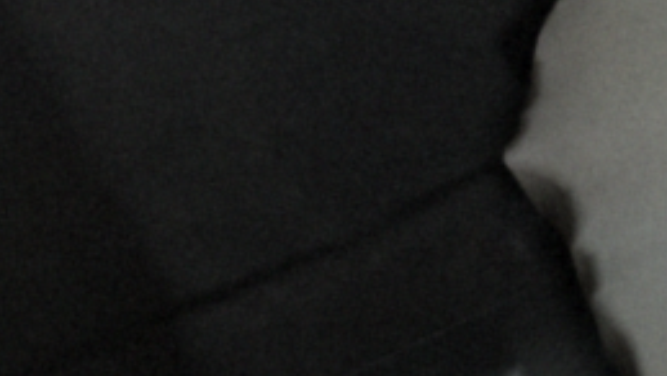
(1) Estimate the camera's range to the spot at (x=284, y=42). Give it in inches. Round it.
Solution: Roughly 7in from the viewpoint.
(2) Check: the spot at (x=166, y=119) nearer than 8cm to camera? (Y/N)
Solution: N
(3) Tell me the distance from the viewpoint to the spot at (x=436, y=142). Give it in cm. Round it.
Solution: It's roughly 18cm from the lens.
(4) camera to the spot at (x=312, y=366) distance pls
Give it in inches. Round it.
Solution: 7in, roughly.
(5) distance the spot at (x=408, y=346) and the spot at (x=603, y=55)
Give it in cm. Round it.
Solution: I get 5cm.
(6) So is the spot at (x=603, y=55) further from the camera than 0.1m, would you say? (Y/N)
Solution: Y
